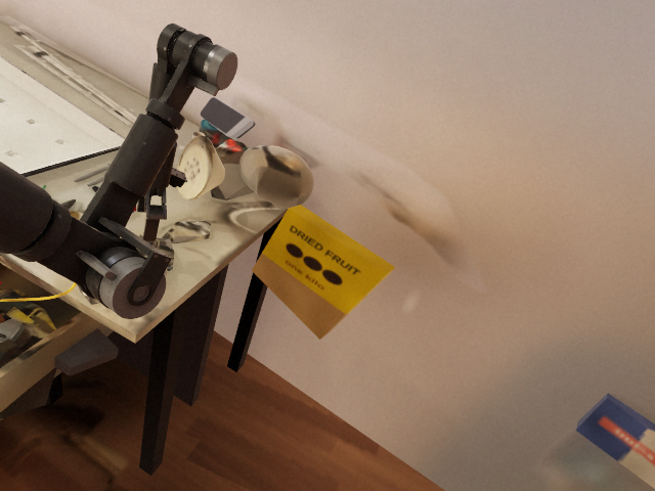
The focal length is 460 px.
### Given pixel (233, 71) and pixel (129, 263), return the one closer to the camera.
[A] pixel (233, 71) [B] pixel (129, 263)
[B]

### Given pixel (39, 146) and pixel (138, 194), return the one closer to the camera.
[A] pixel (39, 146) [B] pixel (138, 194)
[B]

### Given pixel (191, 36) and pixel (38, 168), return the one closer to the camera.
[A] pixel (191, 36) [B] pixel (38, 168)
[A]

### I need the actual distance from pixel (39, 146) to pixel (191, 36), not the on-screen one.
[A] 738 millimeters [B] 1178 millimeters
[A]

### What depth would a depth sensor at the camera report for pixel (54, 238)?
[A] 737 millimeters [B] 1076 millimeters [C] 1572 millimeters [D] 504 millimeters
[D]

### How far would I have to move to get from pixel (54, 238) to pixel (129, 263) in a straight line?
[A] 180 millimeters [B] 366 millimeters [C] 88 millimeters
[C]

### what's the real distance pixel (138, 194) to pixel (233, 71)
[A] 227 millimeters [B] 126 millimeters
[A]

